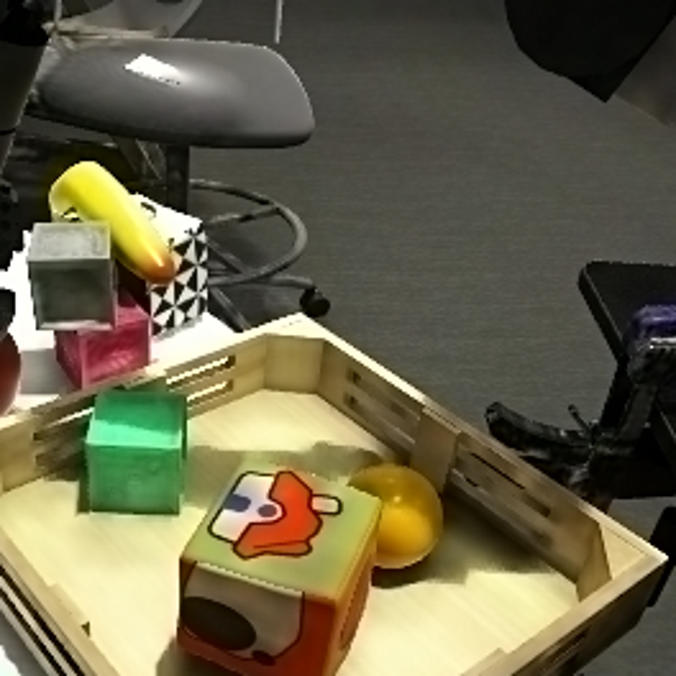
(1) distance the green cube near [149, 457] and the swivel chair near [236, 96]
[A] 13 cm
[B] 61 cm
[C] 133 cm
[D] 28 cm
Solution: C
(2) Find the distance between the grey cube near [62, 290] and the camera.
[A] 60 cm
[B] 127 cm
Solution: A
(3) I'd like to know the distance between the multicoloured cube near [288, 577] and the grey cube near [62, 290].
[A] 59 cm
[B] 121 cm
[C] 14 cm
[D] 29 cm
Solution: D
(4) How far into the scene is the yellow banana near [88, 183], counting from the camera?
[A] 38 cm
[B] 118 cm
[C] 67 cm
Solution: C
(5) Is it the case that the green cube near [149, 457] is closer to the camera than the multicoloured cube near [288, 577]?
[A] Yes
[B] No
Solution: B
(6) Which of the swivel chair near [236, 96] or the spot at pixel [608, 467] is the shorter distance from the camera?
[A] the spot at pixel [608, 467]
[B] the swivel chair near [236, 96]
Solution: A
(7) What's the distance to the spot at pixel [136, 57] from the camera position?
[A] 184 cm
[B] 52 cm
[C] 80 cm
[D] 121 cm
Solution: A
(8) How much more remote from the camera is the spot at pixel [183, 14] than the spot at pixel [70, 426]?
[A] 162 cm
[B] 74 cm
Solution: A
